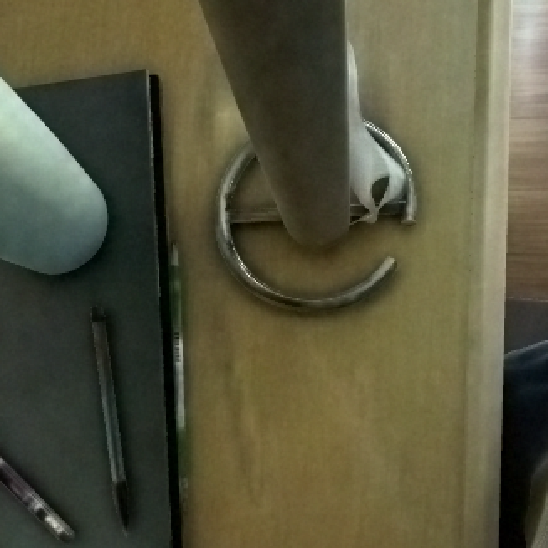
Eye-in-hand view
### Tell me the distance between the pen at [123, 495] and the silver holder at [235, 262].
Roughly 16.7 centimeters.

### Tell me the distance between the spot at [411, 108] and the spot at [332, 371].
Roughly 18.5 centimeters.

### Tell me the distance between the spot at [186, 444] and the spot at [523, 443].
Roughly 24.0 centimeters.

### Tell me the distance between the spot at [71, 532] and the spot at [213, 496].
Roughly 9.2 centimeters.

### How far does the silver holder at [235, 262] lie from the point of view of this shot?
Roughly 36.7 centimeters.

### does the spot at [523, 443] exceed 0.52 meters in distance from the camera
No.

